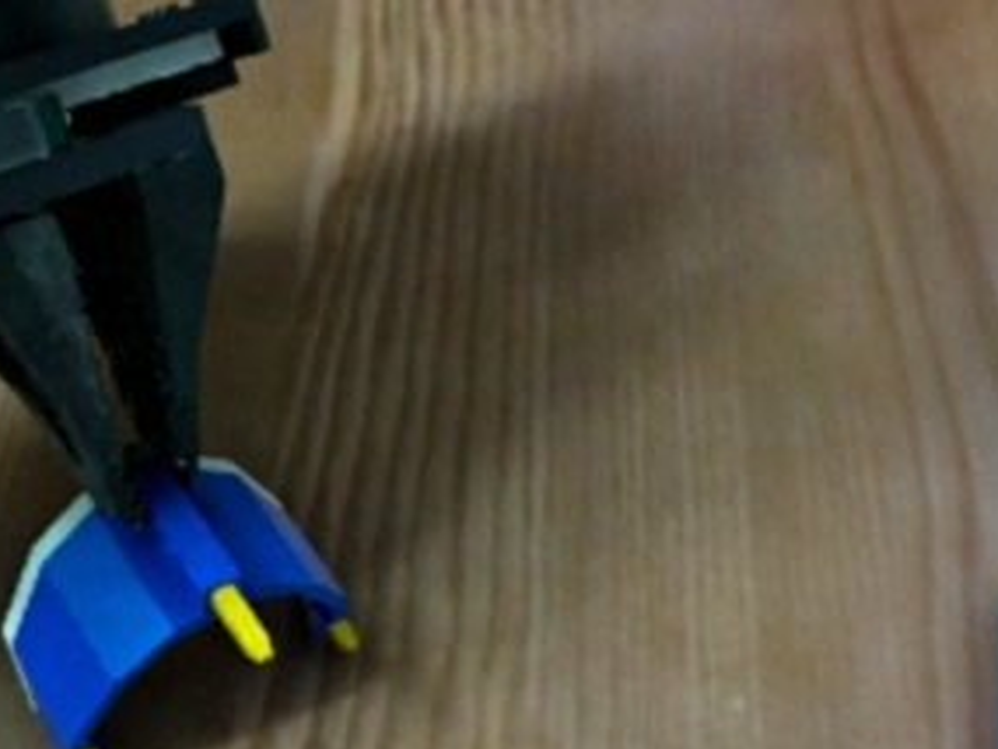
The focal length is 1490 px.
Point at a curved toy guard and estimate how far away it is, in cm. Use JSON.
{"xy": [138, 582], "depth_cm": 34.2}
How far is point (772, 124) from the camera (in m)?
0.538
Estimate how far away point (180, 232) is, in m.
0.310
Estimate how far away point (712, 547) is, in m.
0.434
